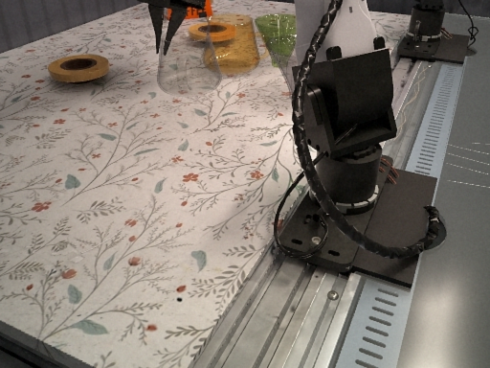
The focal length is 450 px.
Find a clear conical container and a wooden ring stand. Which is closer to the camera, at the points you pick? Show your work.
Clear conical container: pixel (185, 69), depth ≈ 64.5 cm
Wooden ring stand: pixel (76, 70), depth ≈ 74.0 cm
Depths: 64.5 < 74.0
Closer to the camera: clear conical container
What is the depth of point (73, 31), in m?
1.021
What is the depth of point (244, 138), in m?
0.605
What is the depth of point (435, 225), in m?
0.427
